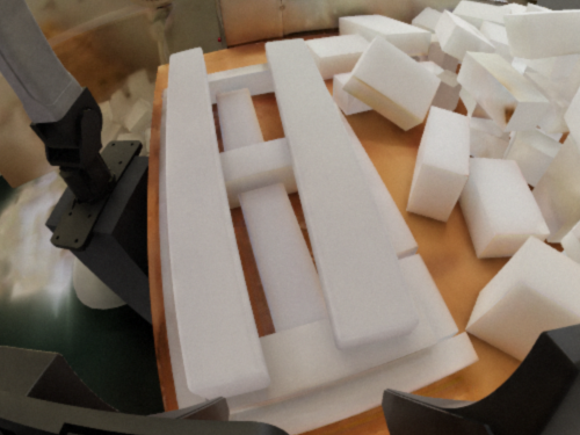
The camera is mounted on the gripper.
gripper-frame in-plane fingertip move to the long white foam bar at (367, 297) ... Right 5.0 cm, down 1.2 cm
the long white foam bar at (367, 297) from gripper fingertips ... 11.8 cm
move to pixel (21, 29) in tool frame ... Left 27.8 cm, up 24.3 cm, forward 18.8 cm
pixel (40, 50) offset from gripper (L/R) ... Left 27.4 cm
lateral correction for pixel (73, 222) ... Left 30.9 cm
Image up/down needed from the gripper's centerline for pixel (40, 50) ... Up
